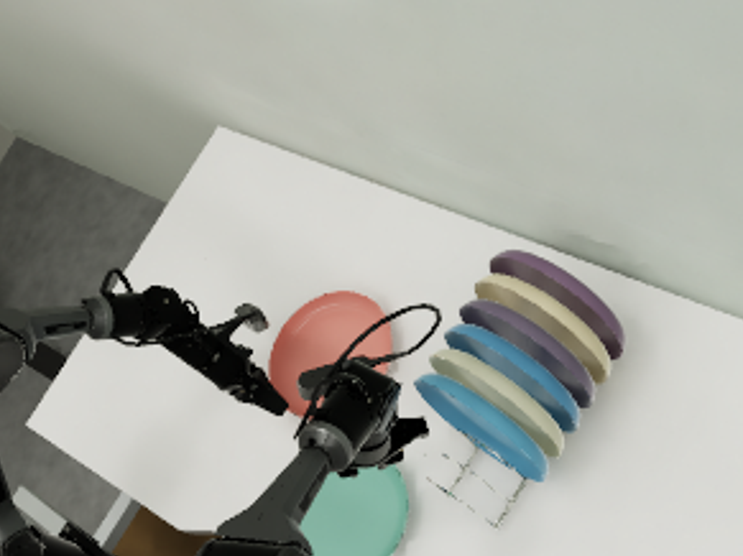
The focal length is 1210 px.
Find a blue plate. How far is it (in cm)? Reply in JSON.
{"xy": [460, 406], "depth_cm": 152.0}
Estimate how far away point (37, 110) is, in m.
2.917
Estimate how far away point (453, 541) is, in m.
1.537
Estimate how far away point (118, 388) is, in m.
1.913
